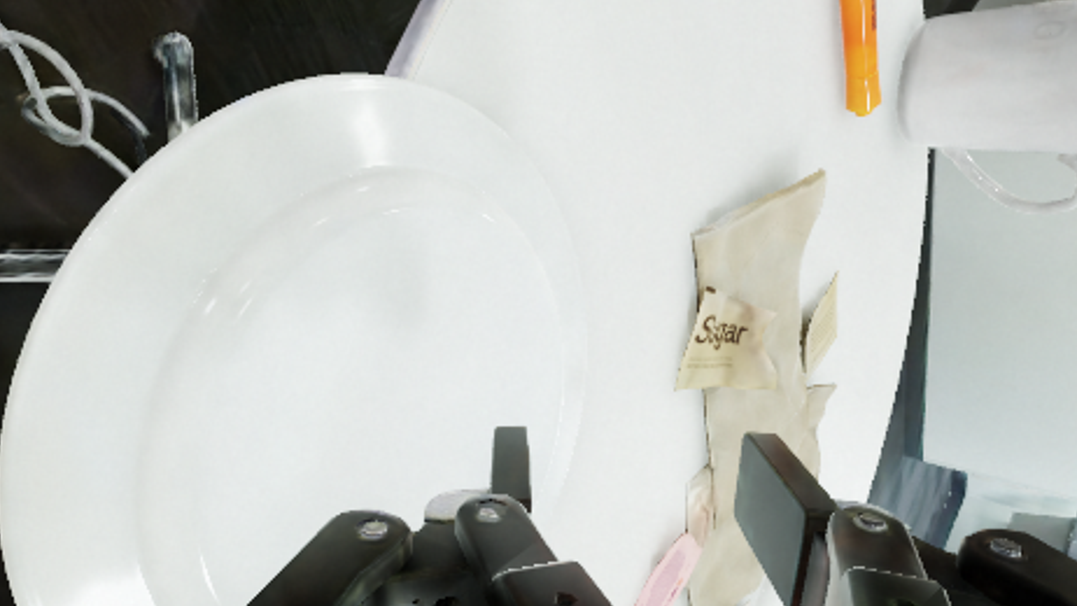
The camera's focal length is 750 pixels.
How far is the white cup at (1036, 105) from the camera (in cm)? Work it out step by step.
Actual size ≈ 13.0 cm
Edge pixels: (1025, 4), (1048, 213)
Size in the image = √((1048 - 1025)² + (213 - 4)²) = 210 px
Depth = focal length × actual size / size in the image = 750 × 13.0 / 210 = 46.4 cm
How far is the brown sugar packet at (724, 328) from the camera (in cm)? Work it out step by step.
Actual size ≈ 4.4 cm
Edge pixels: (724, 294), (724, 386)
Size in the image = 386 - 294 = 92 px
Depth = focal length × actual size / size in the image = 750 × 4.4 / 92 = 35.9 cm
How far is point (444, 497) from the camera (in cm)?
13.8
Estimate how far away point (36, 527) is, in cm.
14.7
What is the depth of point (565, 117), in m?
0.246
